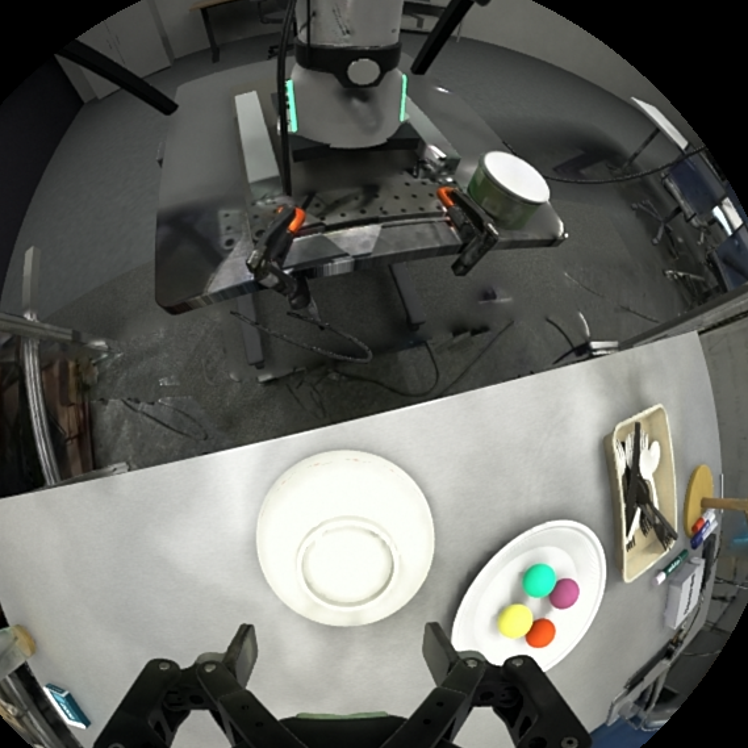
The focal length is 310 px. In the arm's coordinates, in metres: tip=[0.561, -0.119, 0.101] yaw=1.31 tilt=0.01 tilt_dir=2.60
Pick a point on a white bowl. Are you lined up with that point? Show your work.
White bowl: at (350, 546)
Where the gripper would land: (338, 577)
Error right in the image: about 0.008 m
Error up in the image: about 0.027 m
Image right, in the arm's axes = (cos(yaw), sin(yaw)) = (cos(1.31), sin(1.31)) = (0.258, 0.966)
Image up, in the arm's axes = (-sin(yaw), cos(yaw)) = (-0.966, 0.258)
Move = error right * image right + error up * image up = 0.008 * (0.258, 0.966) + 0.027 * (-0.966, 0.258) = (-0.024, 0.015) m
Target = tip + move = (0.561, -0.119) + (-0.024, 0.015) = (0.537, -0.104) m
Length of the move = sqrt((-0.024)^2 + 0.015^2) = 0.028 m
Lined up (within 0.02 m)? 0.028 >= 0.02, so no
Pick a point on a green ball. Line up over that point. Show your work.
Green ball: at (540, 583)
Where the gripper would land: (338, 577)
Error right in the image: about 0.211 m
Error up in the image: about -0.047 m
Image right, in the arm's axes = (cos(yaw), sin(yaw)) = (cos(1.31), sin(1.31)) = (0.258, 0.966)
Image up, in the arm's axes = (-sin(yaw), cos(yaw)) = (-0.966, 0.258)
Move = error right * image right + error up * image up = 0.211 * (0.258, 0.966) + (-0.047) * (-0.966, 0.258) = (0.100, 0.192) m
Target = tip + move = (0.561, -0.119) + (0.100, 0.192) = (0.661, 0.073) m
Length of the move = sqrt(0.100^2 + 0.192^2) = 0.216 m
Lined up before moving (within 0.02 m)? 0.216 >= 0.02, so no
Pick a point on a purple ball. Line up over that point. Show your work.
Purple ball: at (564, 594)
Where the gripper would land: (338, 577)
Error right in the image: about 0.255 m
Error up in the image: about -0.074 m
Image right, in the arm's axes = (cos(yaw), sin(yaw)) = (cos(1.31), sin(1.31)) = (0.258, 0.966)
Image up, in the arm's axes = (-sin(yaw), cos(yaw)) = (-0.966, 0.258)
Move = error right * image right + error up * image up = 0.255 * (0.258, 0.966) + (-0.074) * (-0.966, 0.258) = (0.137, 0.227) m
Target = tip + move = (0.561, -0.119) + (0.137, 0.227) = (0.698, 0.108) m
Length of the move = sqrt(0.137^2 + 0.227^2) = 0.265 m
Lined up before moving (within 0.02 m)? 0.265 >= 0.02, so no
